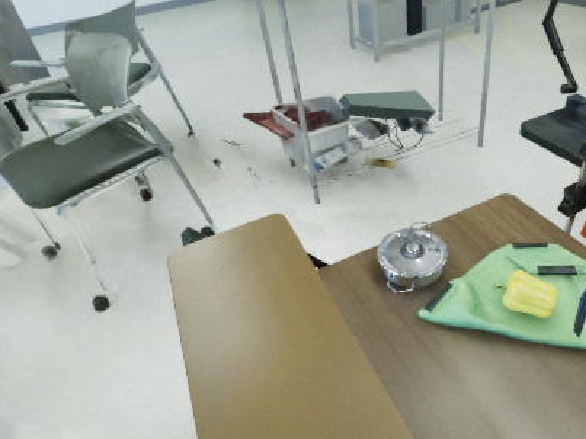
> I'd like the distance from the camera to the silver pot lid located at (419, 260).
1: 105cm
2: 58cm
2: 58cm
> I need to know if point (186, 282) is closer than 100cm to the camera.
1: No
2: Yes
2: Yes
> Check: the yellow bell pepper located at (522, 297) nearer than 30cm to camera?
1: No
2: Yes
1: No
